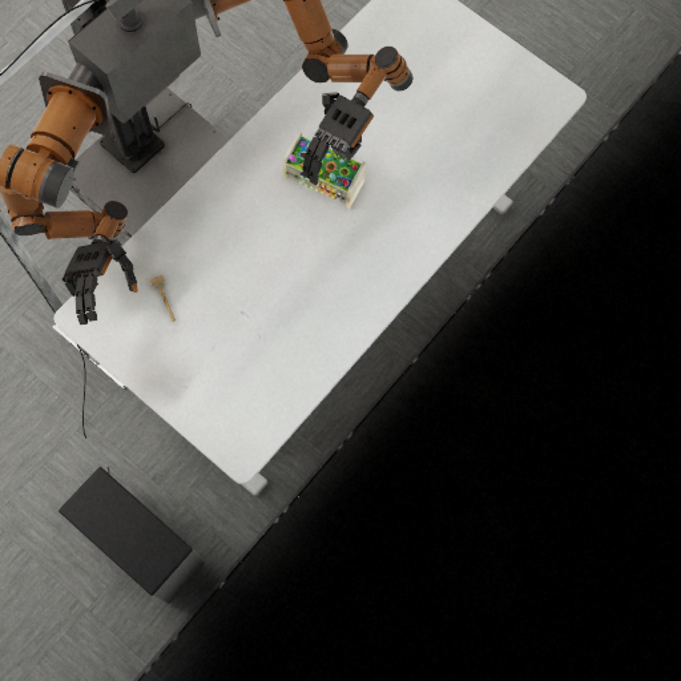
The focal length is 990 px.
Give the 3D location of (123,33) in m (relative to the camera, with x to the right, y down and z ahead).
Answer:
(-0.616, -0.868, 2.808)

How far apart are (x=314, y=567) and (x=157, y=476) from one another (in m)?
0.689

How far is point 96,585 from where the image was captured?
11.968ft

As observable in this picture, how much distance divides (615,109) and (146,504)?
8.576ft

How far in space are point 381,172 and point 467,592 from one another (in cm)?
158.0

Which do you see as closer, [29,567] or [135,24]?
[135,24]

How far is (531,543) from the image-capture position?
3.750 metres

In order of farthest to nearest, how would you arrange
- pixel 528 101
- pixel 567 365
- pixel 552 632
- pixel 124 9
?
pixel 567 365 → pixel 552 632 → pixel 528 101 → pixel 124 9

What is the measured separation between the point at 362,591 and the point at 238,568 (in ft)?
1.531

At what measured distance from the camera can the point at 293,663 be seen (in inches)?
141.14

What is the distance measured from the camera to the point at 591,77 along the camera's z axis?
441.5 centimetres

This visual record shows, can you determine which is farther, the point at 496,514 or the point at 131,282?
the point at 496,514

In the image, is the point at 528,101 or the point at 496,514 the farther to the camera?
the point at 496,514

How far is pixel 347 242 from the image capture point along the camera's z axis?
323.0cm

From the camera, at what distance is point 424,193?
3.297 m

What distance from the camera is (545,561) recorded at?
3730 mm

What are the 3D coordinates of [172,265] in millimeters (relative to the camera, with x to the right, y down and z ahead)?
(-540, -241, 3185)

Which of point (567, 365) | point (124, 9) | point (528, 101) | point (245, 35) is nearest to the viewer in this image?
point (124, 9)

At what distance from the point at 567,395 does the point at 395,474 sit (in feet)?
2.492

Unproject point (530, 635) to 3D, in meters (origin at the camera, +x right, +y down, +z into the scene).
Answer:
(0.697, 1.083, 3.644)

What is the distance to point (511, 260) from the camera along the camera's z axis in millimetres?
4120

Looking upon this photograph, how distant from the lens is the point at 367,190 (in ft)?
10.803

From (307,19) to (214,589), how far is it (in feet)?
6.553
